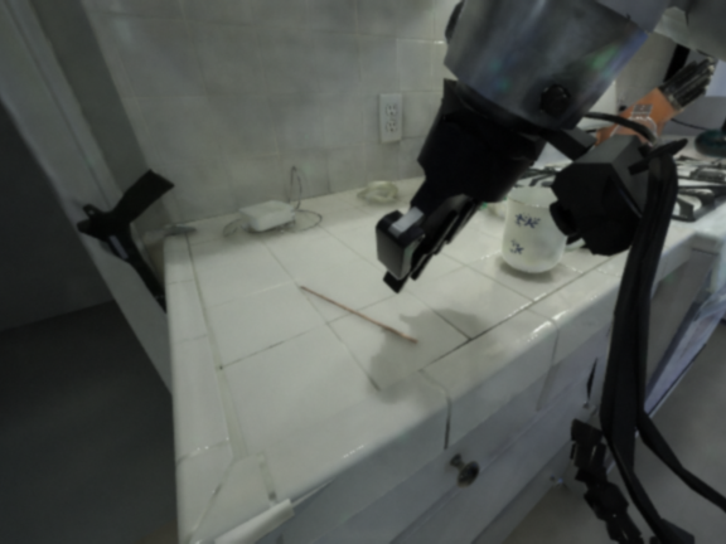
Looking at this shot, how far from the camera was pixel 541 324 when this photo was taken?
0.309m

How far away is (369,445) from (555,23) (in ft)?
0.850

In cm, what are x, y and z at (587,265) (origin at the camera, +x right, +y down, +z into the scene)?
(32.9, -1.0, 41.0)

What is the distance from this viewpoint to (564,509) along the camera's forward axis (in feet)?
2.930

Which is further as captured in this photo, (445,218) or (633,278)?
(445,218)

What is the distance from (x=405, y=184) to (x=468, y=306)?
570 mm

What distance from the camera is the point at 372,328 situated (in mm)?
328

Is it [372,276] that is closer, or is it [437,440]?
[437,440]

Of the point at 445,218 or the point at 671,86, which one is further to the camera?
the point at 671,86

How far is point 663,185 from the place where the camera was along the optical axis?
0.109 m

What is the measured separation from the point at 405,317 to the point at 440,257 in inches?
6.23

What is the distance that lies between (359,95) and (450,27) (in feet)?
1.917

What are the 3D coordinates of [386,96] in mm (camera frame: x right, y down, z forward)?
(64, -440, 751)

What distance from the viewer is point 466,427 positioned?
0.264 metres

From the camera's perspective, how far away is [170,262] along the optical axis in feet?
1.613

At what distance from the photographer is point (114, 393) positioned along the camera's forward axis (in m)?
1.458

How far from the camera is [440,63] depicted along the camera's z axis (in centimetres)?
79.1
